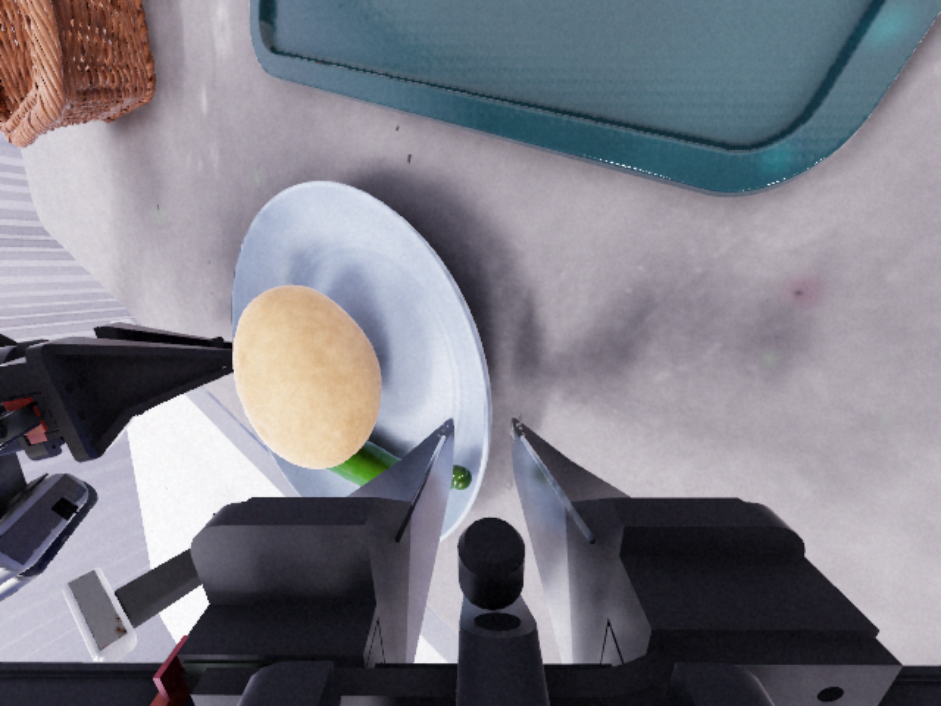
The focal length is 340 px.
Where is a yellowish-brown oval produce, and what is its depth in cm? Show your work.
Location: (281, 349)
Edge pixels: (264, 291), (348, 458)
Apparent size = sqrt((348 - 264)^2 + (458 - 291)^2) = 187 px
Real size ≈ 8.7 cm
Distance = focal length * real size / apparent size = 340 * 8.7 / 187 = 15.8 cm
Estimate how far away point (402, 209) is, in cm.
16.8
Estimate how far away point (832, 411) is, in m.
0.101
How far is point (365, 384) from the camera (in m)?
0.158
